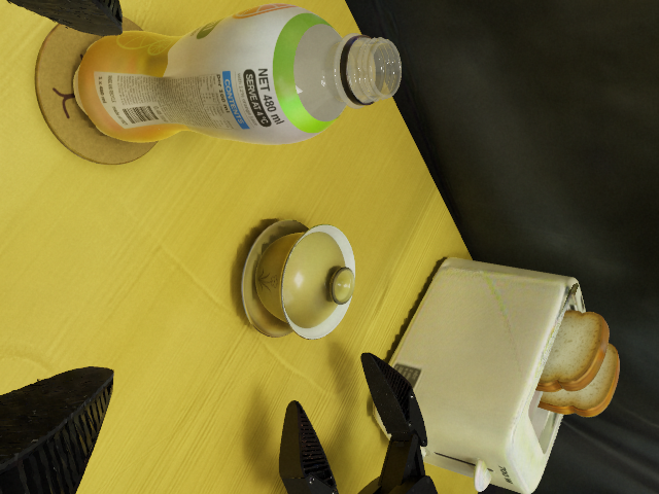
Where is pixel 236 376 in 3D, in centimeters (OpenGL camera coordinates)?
(-7.7, -10.7, -52.7)

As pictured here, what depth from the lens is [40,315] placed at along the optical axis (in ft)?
1.275

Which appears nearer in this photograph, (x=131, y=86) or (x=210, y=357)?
(x=131, y=86)

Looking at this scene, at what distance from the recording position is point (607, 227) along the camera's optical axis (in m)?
0.665

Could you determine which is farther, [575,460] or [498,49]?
[575,460]

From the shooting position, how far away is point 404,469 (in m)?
0.539

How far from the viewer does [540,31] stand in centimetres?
55.5

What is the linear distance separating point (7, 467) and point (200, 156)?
365mm

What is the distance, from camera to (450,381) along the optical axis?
2.127 feet

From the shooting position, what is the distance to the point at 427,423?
64.0 centimetres

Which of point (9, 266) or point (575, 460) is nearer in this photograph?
point (9, 266)

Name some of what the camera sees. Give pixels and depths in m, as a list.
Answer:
- teacup bowl [272, 259]: 0.491 m
- water bottle [217, 95]: 0.299 m
- bread slice [578, 353]: 0.629 m

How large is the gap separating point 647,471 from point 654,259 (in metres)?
0.535

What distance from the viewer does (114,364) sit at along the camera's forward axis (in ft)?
1.423

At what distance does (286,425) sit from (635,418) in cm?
65.0

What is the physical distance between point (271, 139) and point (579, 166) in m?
0.418

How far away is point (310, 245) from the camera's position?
0.488 m

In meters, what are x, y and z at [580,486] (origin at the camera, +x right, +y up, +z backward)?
(0.475, -0.453, -1.206)
